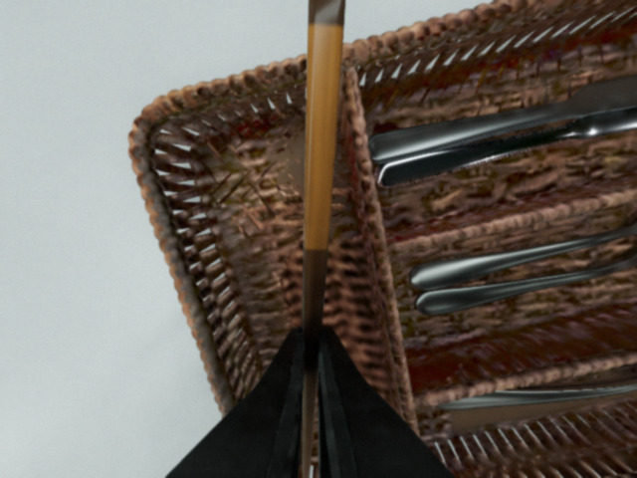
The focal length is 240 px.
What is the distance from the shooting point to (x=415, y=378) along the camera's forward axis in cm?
13.1

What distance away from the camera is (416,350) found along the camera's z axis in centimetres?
15.3

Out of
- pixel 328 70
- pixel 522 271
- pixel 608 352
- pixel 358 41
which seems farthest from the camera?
pixel 522 271

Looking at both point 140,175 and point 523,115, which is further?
point 523,115

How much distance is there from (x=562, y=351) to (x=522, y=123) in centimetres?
12.1

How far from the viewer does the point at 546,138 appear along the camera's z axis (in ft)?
0.421

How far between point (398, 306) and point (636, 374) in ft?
0.500

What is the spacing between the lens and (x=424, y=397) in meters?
0.117

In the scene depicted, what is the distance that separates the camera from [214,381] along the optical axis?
0.109 metres

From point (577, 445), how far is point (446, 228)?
17.0cm

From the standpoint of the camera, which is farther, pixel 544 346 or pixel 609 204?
pixel 544 346

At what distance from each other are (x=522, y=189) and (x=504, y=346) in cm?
9.2

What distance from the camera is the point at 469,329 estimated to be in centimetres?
15.5

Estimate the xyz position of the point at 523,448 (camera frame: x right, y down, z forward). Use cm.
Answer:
(13.1, 13.4, 15.2)

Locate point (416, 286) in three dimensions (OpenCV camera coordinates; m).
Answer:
(0.059, 0.029, 0.145)

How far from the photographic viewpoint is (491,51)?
0.382ft

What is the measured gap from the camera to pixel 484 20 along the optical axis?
8.4 centimetres
